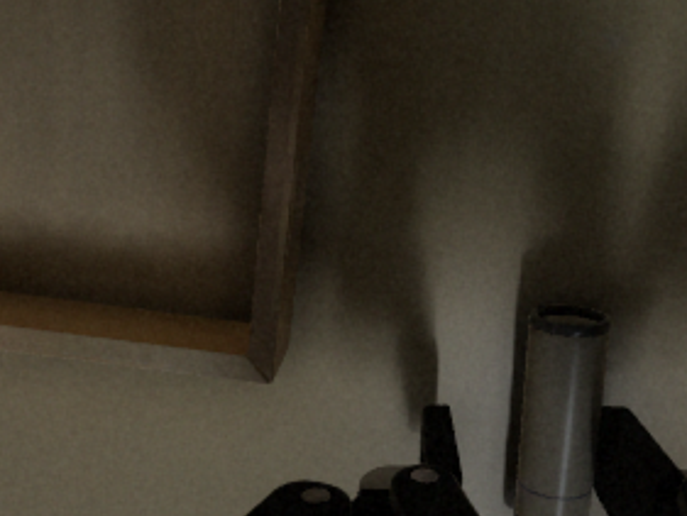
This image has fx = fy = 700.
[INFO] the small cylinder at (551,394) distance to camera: 6.0 inches.
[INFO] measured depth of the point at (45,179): 6.6 inches.
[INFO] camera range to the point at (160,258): 6.6 inches.
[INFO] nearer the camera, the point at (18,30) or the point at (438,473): The point at (438,473).
